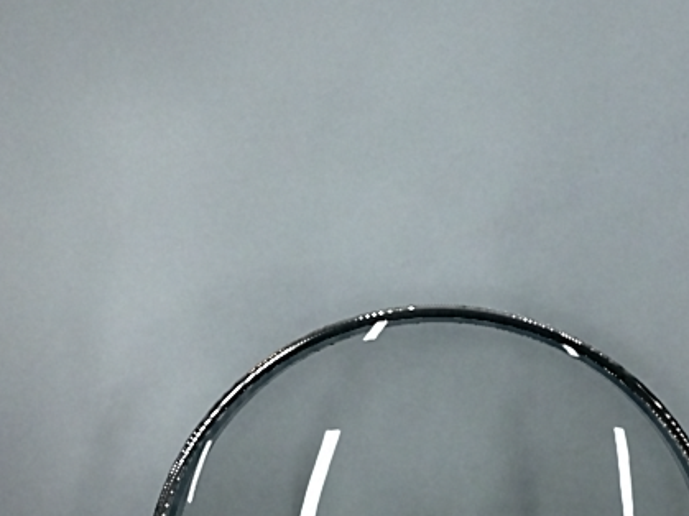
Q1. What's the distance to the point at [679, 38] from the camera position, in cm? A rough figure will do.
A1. 20

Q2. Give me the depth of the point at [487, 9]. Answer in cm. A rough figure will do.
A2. 21

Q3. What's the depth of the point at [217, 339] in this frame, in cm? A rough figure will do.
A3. 22

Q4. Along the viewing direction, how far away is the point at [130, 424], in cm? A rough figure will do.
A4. 23

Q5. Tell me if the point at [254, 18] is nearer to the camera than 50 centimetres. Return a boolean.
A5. true

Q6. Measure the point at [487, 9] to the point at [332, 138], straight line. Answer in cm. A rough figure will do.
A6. 7

